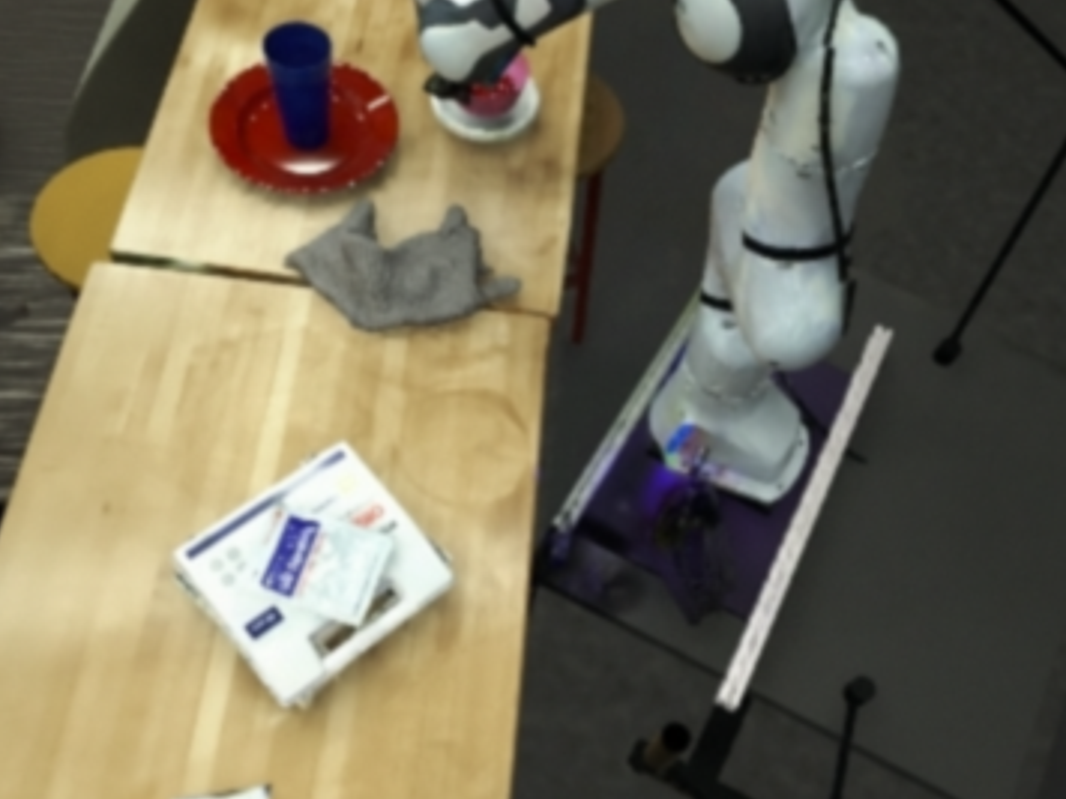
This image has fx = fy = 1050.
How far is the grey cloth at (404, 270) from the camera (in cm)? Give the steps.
True size ≈ 21.2 cm
Edges: (344, 314), (469, 224)
Size in the image = √((469 - 344)² + (314 - 224)²) = 154 px
Depth = focal length · true size / size in the image = 1050 · 21.2 / 154 = 144.5 cm
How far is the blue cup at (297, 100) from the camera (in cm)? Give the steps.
True size ≈ 16.0 cm
Edges: (297, 21), (297, 148)
Size in the image = 148 - 21 = 127 px
Depth = focal length · true size / size in the image = 1050 · 16.0 / 127 = 132.3 cm
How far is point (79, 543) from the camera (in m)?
1.185
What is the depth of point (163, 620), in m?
1.154
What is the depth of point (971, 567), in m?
1.444
